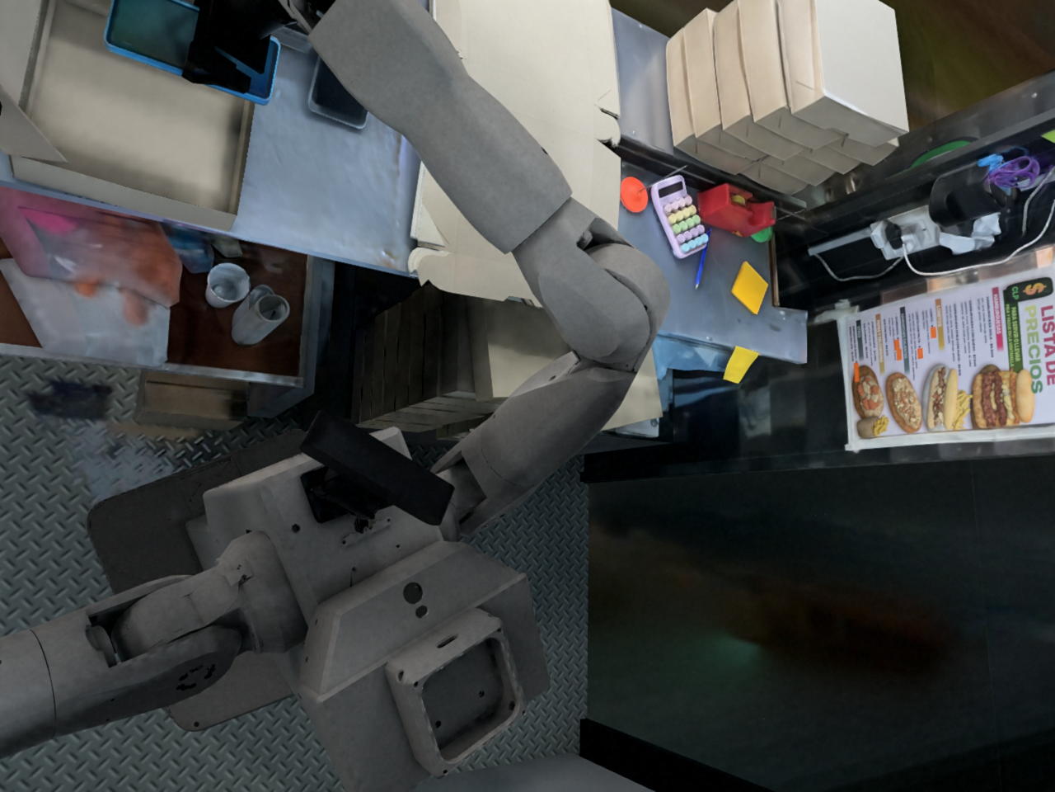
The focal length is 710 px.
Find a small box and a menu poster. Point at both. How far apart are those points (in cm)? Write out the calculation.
Small box: pixel (780, 147), depth ≈ 128.7 cm
Menu poster: pixel (989, 386), depth ≈ 136.5 cm
Difference in the image plane ≈ 61.3 cm
Depth difference = 136.5 - 128.7 = 7.8 cm
Distance = √(difference in the image plane² + depth difference²) = √(61.3² + 7.8²) = 61.8 cm
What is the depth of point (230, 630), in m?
0.817
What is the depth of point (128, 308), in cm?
125.1
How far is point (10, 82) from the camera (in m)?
0.735
